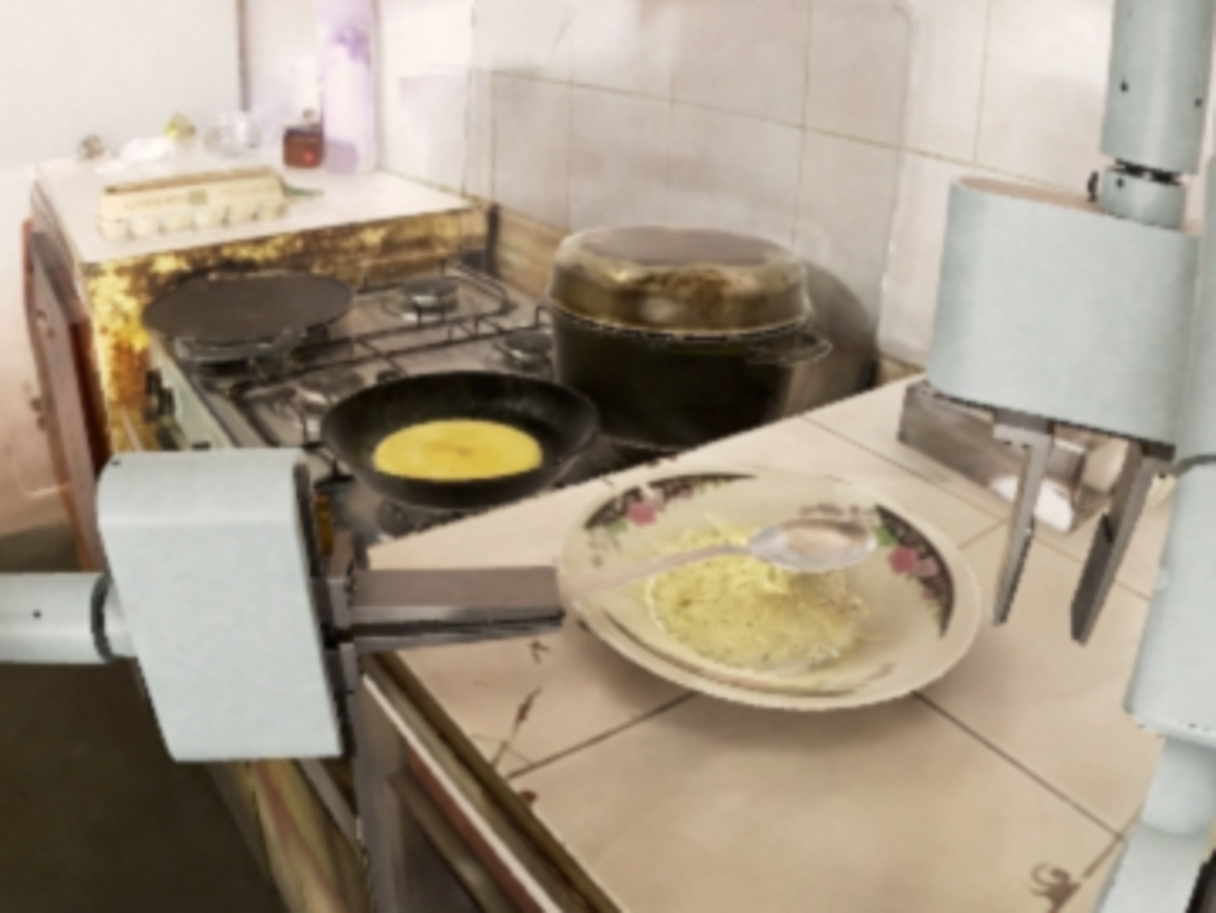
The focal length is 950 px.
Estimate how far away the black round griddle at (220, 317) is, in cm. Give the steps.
Real size ~ 26.7 cm
Edges: (141, 324), (353, 306)
Size in the image = sqrt((353 - 141)**2 + (324 - 306)**2) = 213 px
Depth = focal length * real size / size in the image = 950 * 26.7 / 213 = 119.1 cm
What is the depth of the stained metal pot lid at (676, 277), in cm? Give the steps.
Real size ~ 22.2 cm
Edges: (553, 277), (804, 277)
Size in the image = 804 - 553 = 251 px
Depth = focal length * real size / size in the image = 950 * 22.2 / 251 = 84.0 cm
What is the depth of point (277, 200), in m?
1.37
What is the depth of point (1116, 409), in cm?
30.9
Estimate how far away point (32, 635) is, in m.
0.39
